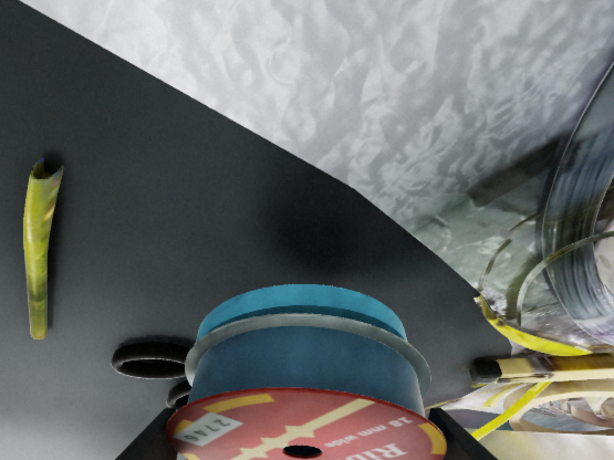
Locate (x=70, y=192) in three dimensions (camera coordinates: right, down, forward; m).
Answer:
(-0.088, -0.014, 0.126)

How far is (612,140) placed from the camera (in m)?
0.12

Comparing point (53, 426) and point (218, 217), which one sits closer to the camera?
point (218, 217)

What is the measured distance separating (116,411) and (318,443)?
245 millimetres

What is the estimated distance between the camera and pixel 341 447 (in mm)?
96

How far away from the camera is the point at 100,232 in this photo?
0.460 feet

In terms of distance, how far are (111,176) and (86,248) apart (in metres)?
0.04

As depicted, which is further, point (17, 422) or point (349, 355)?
point (17, 422)

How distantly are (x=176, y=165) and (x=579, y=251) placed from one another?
0.17m

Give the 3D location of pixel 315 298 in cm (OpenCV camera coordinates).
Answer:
(0.2, 1.9, 9.6)

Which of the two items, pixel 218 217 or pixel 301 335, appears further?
pixel 218 217

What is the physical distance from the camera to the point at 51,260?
0.491 feet

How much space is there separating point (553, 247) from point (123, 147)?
0.17 meters

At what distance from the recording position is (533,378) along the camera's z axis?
0.22 metres

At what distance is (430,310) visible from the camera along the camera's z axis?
0.19m

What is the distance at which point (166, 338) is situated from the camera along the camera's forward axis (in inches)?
7.79

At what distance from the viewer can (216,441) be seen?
9.7cm
